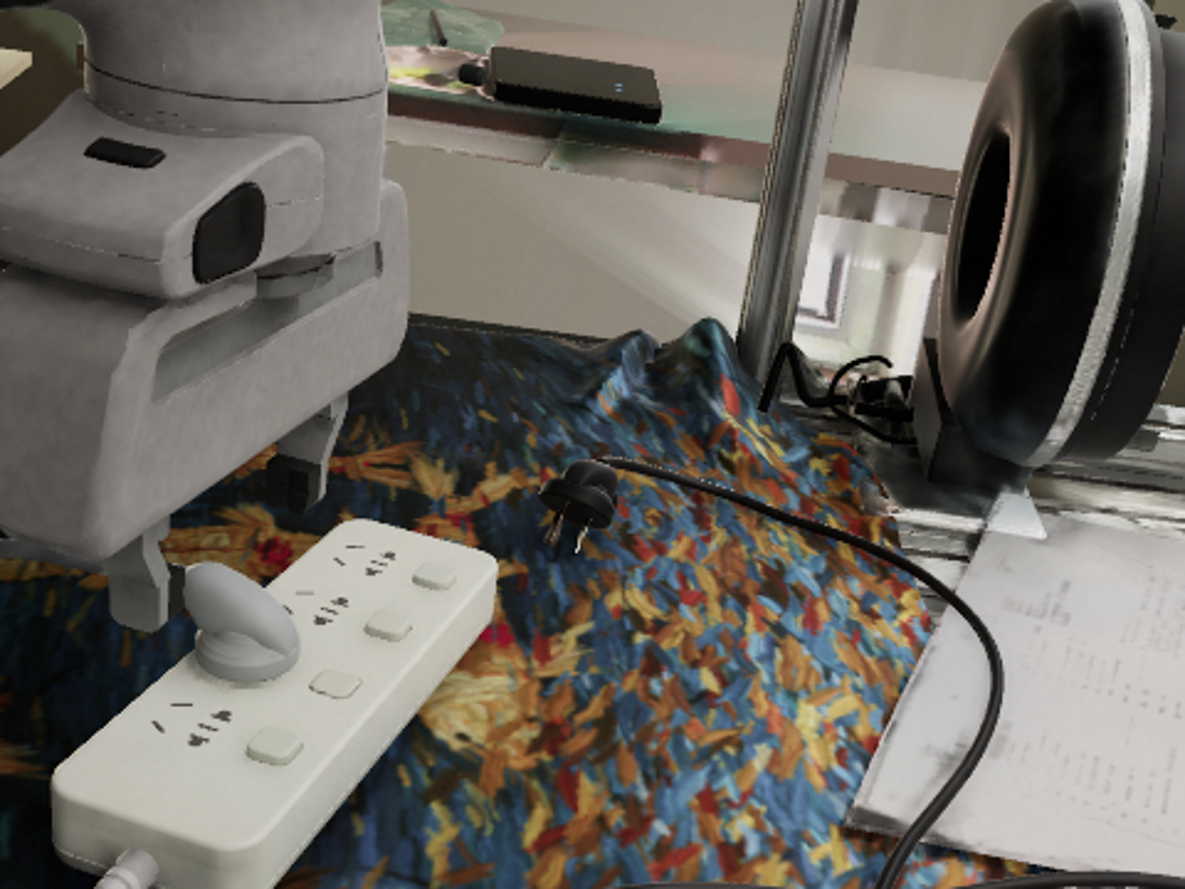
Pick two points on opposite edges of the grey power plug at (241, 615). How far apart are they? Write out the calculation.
Actual size ≈ 3.7 cm
Edges: (241, 572), (241, 680)
Size in the image = 680 - 572 = 108 px
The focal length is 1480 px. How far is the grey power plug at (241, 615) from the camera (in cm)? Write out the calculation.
Depth = focal length · actual size / size in the image = 1480 · 3.7 / 108 = 50.7 cm
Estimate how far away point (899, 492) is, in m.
0.774
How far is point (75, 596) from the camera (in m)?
0.596
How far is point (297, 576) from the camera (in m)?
0.578
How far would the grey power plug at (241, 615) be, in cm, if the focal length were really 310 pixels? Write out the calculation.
Depth = focal length · actual size / size in the image = 310 · 3.7 / 108 = 10.6 cm
